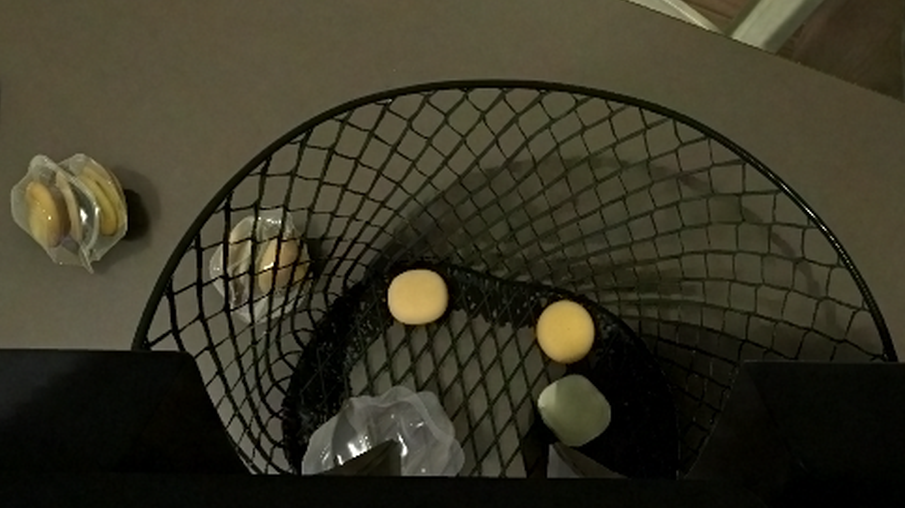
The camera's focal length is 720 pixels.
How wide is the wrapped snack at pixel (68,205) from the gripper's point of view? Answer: 4.0 cm
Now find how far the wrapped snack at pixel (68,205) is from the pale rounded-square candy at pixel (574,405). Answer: 20.1 cm
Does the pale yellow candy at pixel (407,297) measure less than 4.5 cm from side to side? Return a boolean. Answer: true
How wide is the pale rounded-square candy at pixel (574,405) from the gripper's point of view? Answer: 2.6 cm
